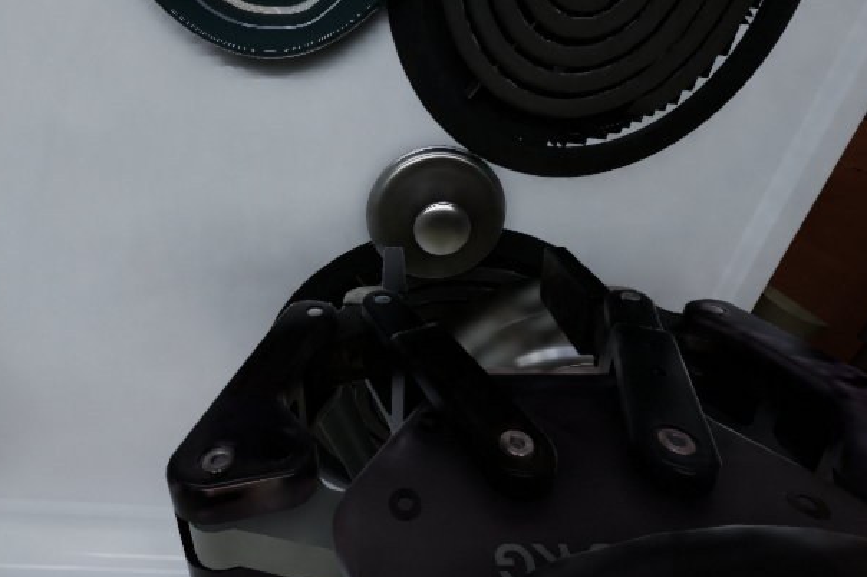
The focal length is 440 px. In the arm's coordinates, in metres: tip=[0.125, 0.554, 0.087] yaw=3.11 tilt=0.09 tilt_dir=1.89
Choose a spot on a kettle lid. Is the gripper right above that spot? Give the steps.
Kettle lid: pixel (435, 223)
Spot straight below the gripper: (448, 217)
Gap right in the image ≈ -0.007 m
Gap up in the image ≈ -0.002 m
Image right, in the arm's axes = (cos(yaw), sin(yaw)) = (cos(3.11), sin(3.11)) = (-1.000, 0.032)
Image up, in the arm's axes = (-sin(yaw), cos(yaw)) = (-0.032, -1.000)
Move = gap right · image right + gap up · image up = -0.007 · (-1.000, 0.032) + (-0.002) · (-0.032, -1.000) = (0.007, 0.002) m
Target = tip + move = (0.125, 0.554) + (0.007, 0.002) = (0.132, 0.556) m
Length of the move = √(0.007² + 0.002²) = 0.007 m
Lined up (within 0.02 m)? 0.007 < 0.02, so yes
